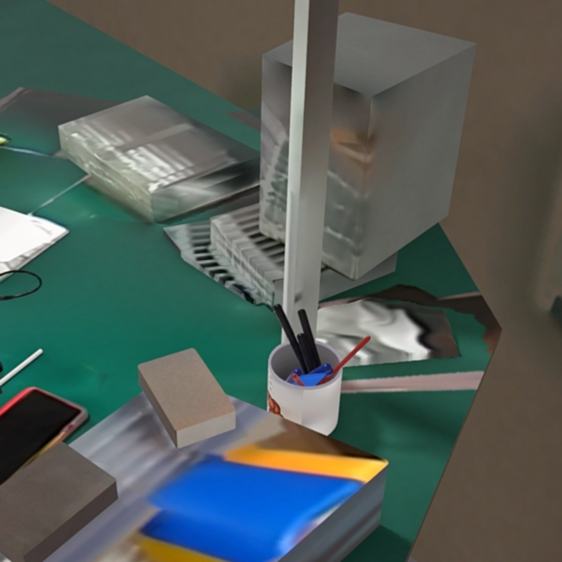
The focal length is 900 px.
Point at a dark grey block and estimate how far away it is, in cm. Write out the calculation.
Pixel: (51, 520)
Edges: (20, 470), (74, 535)
Size in pixels = √((74 - 20)² + (535 - 470)²) = 85 px
Physical size ≈ 7.5 cm
Depth = focal length × physical size / size in pixels = 900 × 7.5 / 85 = 79.4 cm
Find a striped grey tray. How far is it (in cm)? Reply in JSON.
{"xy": [193, 240], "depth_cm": 124.0}
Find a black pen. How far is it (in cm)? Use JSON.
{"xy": [315, 355], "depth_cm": 96.1}
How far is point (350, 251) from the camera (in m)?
1.086
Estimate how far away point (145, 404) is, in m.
0.868
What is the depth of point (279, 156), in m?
1.099
